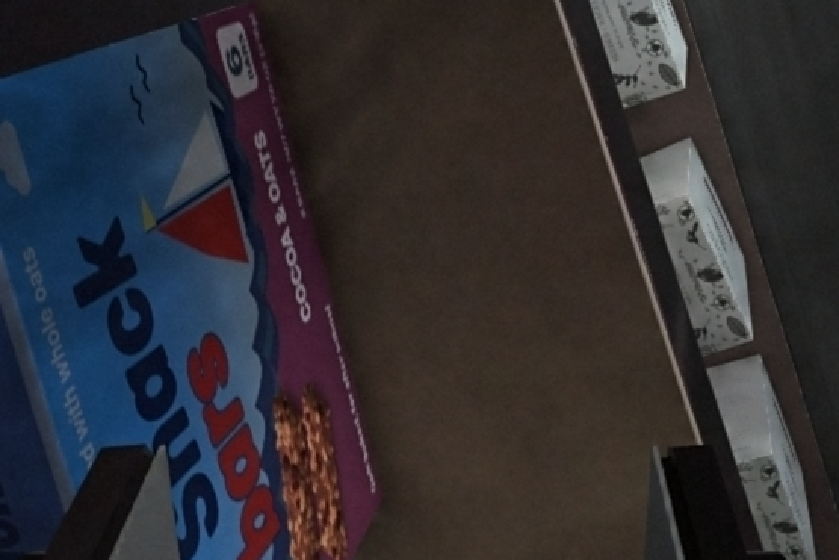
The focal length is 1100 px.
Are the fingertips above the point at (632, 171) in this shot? No
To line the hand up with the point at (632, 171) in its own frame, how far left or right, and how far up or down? 5.7 centimetres right and 3.8 centimetres down
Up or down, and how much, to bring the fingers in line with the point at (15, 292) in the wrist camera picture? 0.2 centimetres up
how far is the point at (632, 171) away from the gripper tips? 22.0 centimetres
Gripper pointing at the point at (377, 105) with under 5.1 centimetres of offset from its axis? Yes
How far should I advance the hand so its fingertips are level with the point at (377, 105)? 18.4 centimetres
